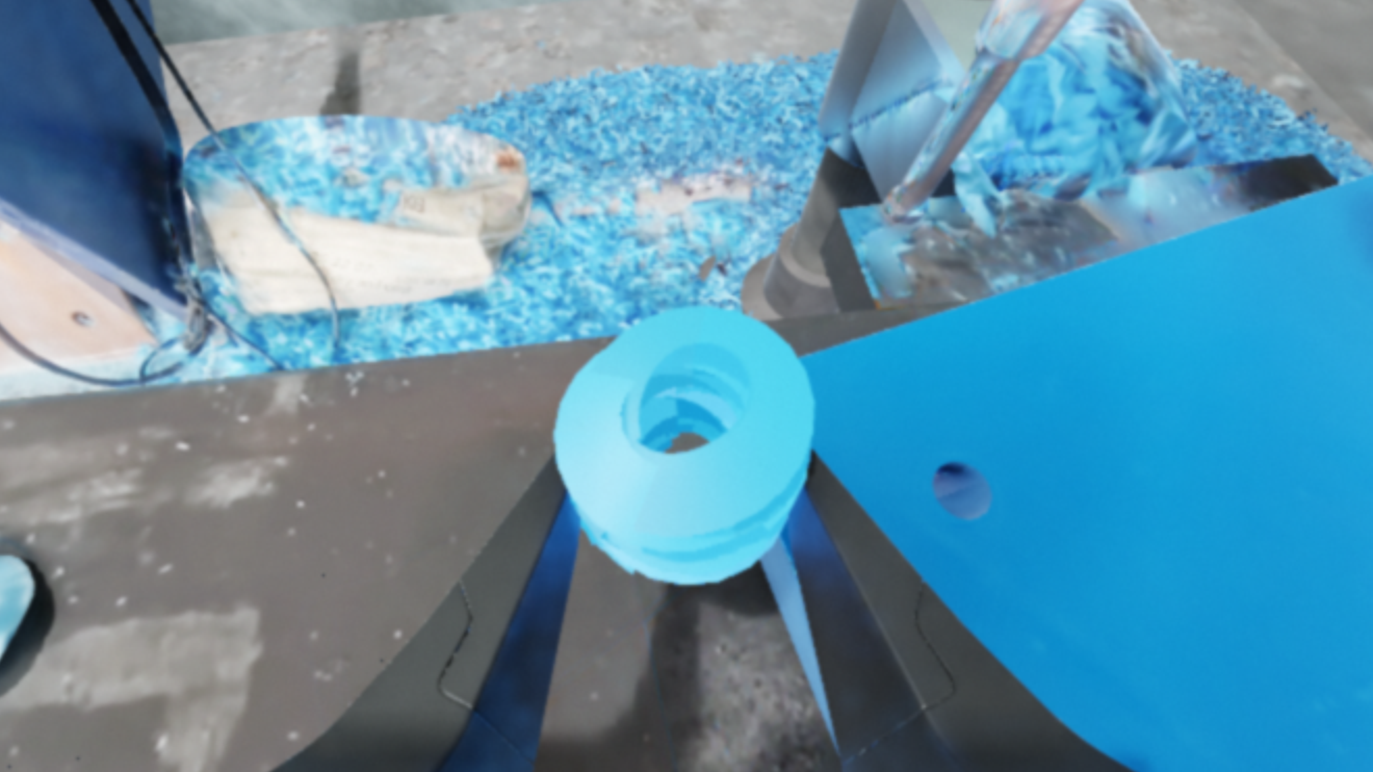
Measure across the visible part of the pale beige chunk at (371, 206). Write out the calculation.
Physical span: about 36.5 cm
Edge pixels: (280, 220), (530, 184)
Span in the image = sqrt((530 - 280)^2 + (220 - 184)^2) = 253 px
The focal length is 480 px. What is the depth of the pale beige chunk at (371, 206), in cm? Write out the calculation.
Distance from the camera = focal length * physical span / span in the image = 480 * 36.5 / 253 = 69.2 cm
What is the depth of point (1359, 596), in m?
0.145
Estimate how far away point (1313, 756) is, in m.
0.130
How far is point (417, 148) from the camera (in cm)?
69.7
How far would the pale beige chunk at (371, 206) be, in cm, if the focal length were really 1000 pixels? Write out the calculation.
Distance from the camera = focal length * physical span / span in the image = 1000 * 36.5 / 253 = 144.3 cm
